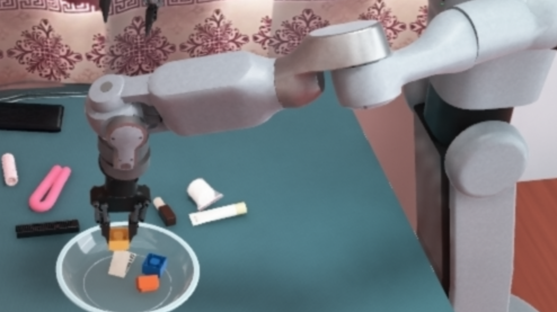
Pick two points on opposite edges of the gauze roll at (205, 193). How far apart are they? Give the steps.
Actual size ≈ 5.1 cm
Endpoints: (196, 180), (211, 203)
Size in the image = √((211 − 196)² + (203 − 180)²) = 27 px
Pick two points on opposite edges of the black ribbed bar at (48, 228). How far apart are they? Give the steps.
Actual size ≈ 10.5 cm
Endpoints: (16, 232), (79, 225)
Size in the image = √((79 − 16)² + (232 − 225)²) = 63 px
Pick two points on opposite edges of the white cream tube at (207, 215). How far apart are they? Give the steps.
Actual size ≈ 8.0 cm
Endpoints: (190, 219), (235, 209)
Size in the image = √((235 − 190)² + (219 − 209)²) = 46 px
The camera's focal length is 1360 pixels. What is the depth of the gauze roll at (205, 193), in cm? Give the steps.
Distance = focal length × actual size ÷ size in the image = 1360 × 5.1 ÷ 27 = 256.9 cm
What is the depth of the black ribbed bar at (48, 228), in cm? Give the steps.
Distance = focal length × actual size ÷ size in the image = 1360 × 10.5 ÷ 63 = 226.7 cm
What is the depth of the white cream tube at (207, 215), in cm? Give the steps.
Distance = focal length × actual size ÷ size in the image = 1360 × 8.0 ÷ 46 = 236.5 cm
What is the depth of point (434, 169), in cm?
238.5
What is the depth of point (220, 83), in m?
1.852
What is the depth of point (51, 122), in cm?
253.4
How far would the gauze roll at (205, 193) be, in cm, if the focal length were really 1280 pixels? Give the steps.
Distance = focal length × actual size ÷ size in the image = 1280 × 5.1 ÷ 27 = 241.8 cm
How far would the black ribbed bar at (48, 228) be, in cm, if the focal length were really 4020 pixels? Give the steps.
Distance = focal length × actual size ÷ size in the image = 4020 × 10.5 ÷ 63 = 670.0 cm
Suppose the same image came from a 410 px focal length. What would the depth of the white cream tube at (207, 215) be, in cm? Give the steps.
Distance = focal length × actual size ÷ size in the image = 410 × 8.0 ÷ 46 = 71.3 cm
